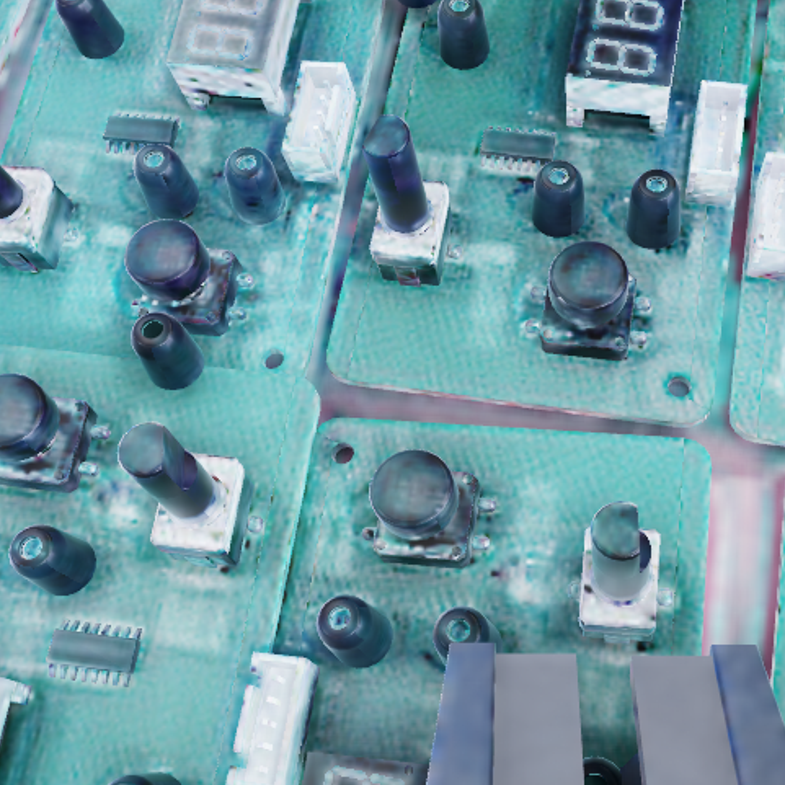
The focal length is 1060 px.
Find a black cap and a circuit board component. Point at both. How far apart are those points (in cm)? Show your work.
Black cap: pixel (175, 363), depth ≈ 13.0 cm
Circuit board component: pixel (607, 164), depth ≈ 14.7 cm
Offset in the image plane ≈ 6.2 cm
Depth offset = 14.7 - 13.0 = 1.7 cm
Distance = √(offset in the image plane² + depth offset²) = √(6.2² + 1.7²) = 6.4 cm
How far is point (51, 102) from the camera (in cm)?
15.5
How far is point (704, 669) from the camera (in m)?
0.097
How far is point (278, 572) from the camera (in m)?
0.127
